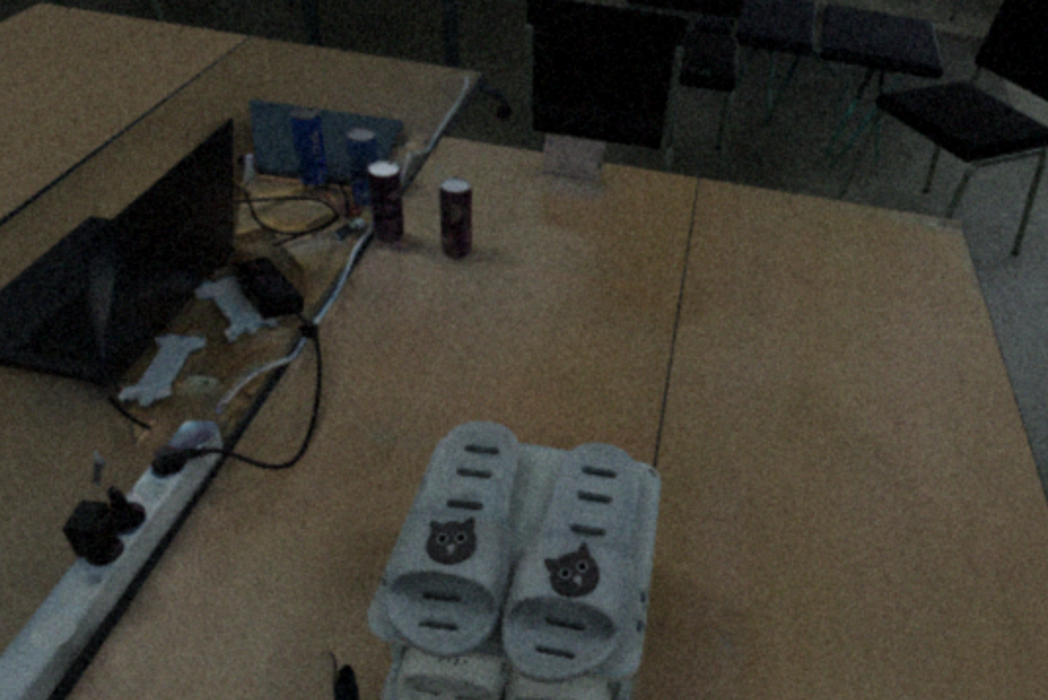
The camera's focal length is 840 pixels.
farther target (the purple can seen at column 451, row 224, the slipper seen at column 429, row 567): purple can
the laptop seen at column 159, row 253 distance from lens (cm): 117
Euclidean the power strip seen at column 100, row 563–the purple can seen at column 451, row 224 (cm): 73
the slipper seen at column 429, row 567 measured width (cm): 10
